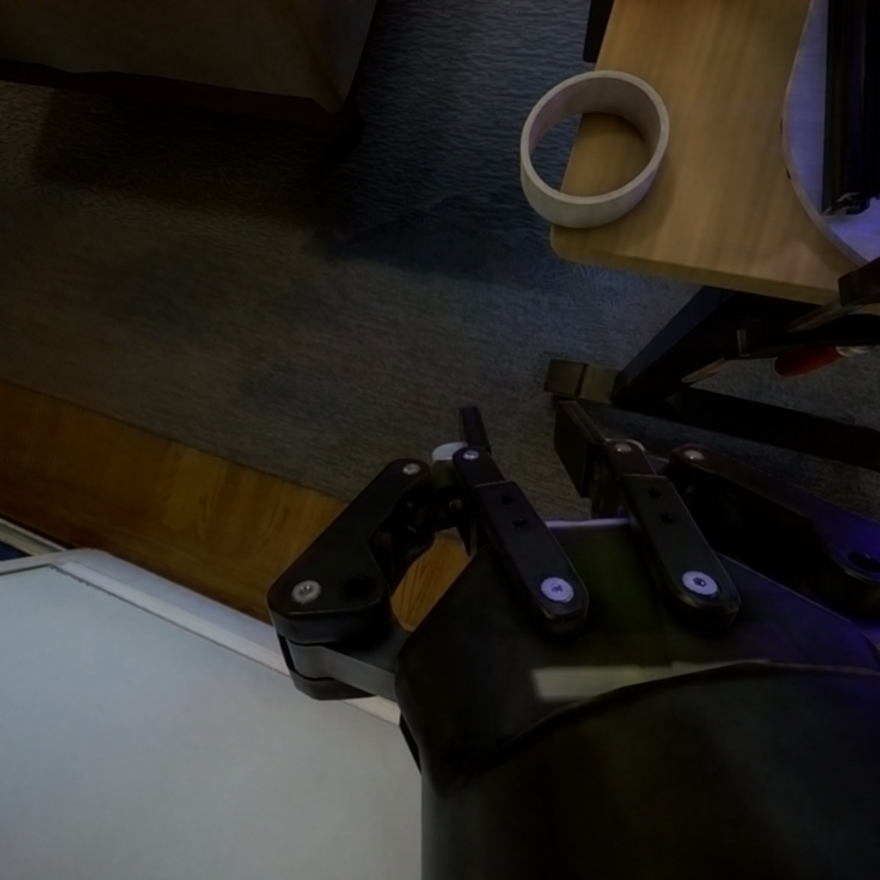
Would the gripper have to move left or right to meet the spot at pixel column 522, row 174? Right
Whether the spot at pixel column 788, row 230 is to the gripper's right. Yes
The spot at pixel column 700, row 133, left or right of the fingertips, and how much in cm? Right: 13.9 centimetres
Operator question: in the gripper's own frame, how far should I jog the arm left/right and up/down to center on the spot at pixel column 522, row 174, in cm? Right: 2.7 centimetres and up: 10.5 centimetres
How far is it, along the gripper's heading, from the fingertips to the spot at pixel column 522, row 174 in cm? 16.7 centimetres
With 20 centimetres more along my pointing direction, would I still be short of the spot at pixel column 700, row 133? No
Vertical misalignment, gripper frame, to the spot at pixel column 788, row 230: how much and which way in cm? Up: 7.2 centimetres
